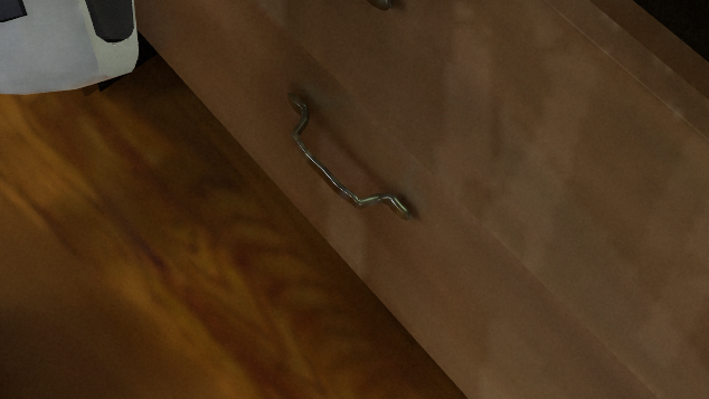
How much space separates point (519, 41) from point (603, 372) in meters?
0.270

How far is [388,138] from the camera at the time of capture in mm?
787

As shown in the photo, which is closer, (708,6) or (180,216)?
(708,6)

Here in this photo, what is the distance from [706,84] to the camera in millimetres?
467

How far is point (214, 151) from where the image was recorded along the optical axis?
126.1cm

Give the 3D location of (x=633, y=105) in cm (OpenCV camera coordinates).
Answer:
(10.9, -3.7, 49.4)

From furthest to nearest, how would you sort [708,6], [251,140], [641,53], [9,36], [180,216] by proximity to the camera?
1. [180,216]
2. [251,140]
3. [708,6]
4. [641,53]
5. [9,36]

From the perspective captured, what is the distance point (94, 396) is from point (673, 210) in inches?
29.34

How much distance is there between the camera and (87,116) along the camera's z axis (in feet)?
4.203

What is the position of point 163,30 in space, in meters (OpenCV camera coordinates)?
(-0.167, -0.148, 1.079)

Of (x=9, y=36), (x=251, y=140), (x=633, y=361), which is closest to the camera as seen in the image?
(x=9, y=36)

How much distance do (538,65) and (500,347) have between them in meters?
0.357

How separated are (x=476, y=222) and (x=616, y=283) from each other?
16.0 centimetres

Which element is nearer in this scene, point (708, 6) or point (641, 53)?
point (641, 53)

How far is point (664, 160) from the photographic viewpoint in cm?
50.1

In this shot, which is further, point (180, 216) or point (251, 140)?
point (180, 216)

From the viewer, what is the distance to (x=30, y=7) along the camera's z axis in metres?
0.386

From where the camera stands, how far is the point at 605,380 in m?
0.738

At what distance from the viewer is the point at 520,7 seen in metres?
0.516

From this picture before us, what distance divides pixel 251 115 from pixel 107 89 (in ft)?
1.100

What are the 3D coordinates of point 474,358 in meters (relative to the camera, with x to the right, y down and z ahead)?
(0.086, 0.114, 0.915)

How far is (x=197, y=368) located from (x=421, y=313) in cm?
28.6

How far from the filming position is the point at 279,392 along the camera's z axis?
1.144 metres
